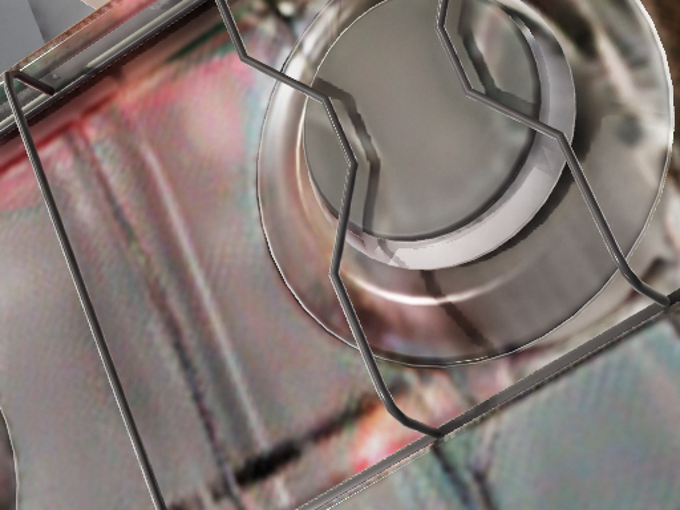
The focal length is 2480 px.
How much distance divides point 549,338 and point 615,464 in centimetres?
5.1

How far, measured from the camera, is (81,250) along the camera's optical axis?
83.0 cm

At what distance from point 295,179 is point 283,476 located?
94 millimetres

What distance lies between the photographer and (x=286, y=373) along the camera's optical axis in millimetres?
781

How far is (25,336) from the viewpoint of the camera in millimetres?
833

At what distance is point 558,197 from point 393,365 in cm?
7.5

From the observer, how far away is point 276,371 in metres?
0.783

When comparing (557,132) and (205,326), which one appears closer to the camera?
(557,132)

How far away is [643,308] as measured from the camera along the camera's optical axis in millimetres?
722

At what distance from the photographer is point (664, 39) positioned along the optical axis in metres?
0.746

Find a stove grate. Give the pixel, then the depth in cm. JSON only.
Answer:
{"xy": [380, 388], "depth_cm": 72.1}

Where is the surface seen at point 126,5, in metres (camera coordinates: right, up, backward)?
(-0.071, 0.083, -0.831)

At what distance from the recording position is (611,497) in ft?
2.316

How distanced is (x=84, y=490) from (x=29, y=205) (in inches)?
4.08

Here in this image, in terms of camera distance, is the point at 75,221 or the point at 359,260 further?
the point at 75,221

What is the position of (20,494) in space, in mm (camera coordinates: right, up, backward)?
(-105, -79, -818)

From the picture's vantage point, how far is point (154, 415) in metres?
0.801

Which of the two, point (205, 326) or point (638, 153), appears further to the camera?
point (205, 326)
